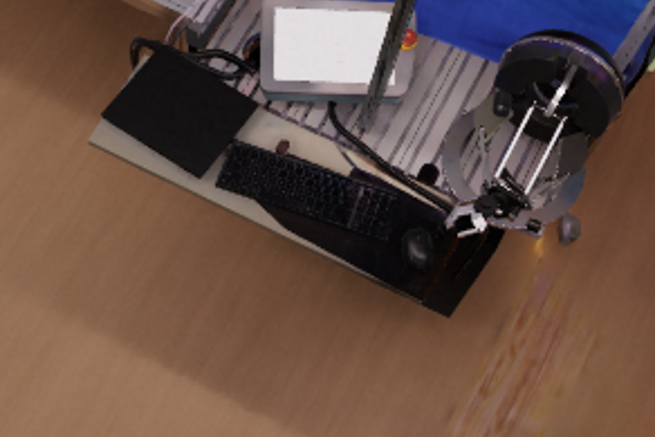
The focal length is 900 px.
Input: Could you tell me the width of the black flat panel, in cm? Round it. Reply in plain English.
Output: Close to 25 centimetres.
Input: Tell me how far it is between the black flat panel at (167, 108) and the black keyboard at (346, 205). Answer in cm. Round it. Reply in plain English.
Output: Close to 42 centimetres.
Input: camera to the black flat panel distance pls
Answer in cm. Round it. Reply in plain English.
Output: I'd estimate 183 centimetres.
